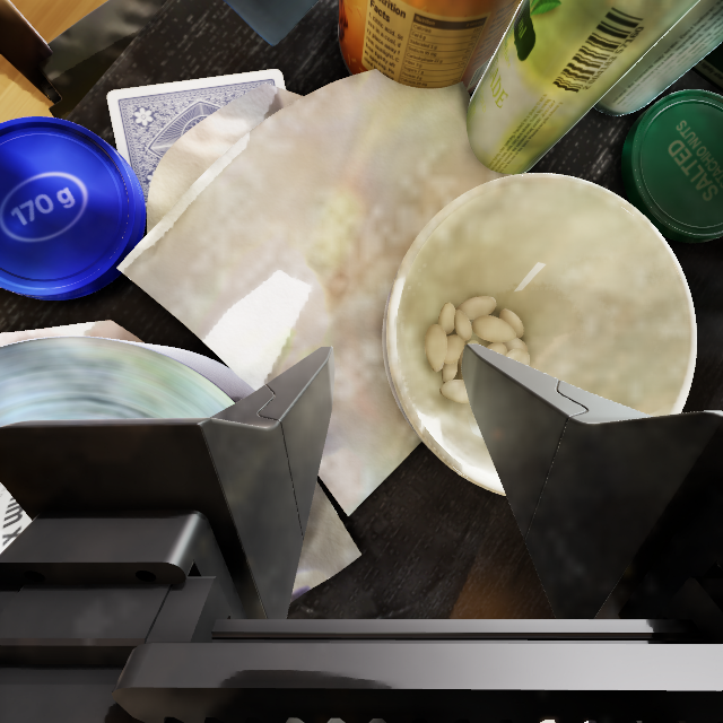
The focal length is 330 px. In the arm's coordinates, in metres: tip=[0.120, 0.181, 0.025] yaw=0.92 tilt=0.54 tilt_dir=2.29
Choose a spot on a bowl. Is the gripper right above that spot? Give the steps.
Bowl: pixel (639, 320)
Where the gripper would land: (394, 360)
Error right in the picture ≈ 0.105 m
Error up in the picture ≈ 0.014 m
Picture right, in the arm's axes = (cos(yaw), sin(yaw)) = (cos(0.92), sin(0.92)) = (0.606, 0.796)
Picture up, in the arm's axes = (-sin(yaw), cos(yaw)) = (-0.796, 0.606)
Move = error right × picture right + error up × picture up = 0.105 × (0.606, 0.796) + 0.014 × (-0.796, 0.606) = (0.052, 0.092) m
Target = tip + move = (0.120, 0.181) + (0.052, 0.092) = (0.172, 0.273) m
Length of the move = √(0.052² + 0.092²) = 0.106 m
Lined up (within 0.02 m)? 0.106 ≥ 0.02, so no
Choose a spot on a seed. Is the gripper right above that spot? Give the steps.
Seed: pixel (480, 307)
Where the gripper would land: (394, 360)
Error right in the picture ≈ 0.054 m
Error up in the picture ≈ 0.028 m
Picture right, in the arm's axes = (cos(yaw), sin(yaw)) = (cos(0.92), sin(0.92)) = (0.606, 0.796)
Picture up, in the arm's axes = (-sin(yaw), cos(yaw)) = (-0.796, 0.606)
Move = error right × picture right + error up × picture up = 0.054 × (0.606, 0.796) + 0.028 × (-0.796, 0.606) = (0.010, 0.060) m
Target = tip + move = (0.120, 0.181) + (0.010, 0.060) = (0.130, 0.241) m
Length of the move = √(0.010² + 0.060²) = 0.061 m
Lined up (within 0.02 m)? 0.061 ≥ 0.02, so no
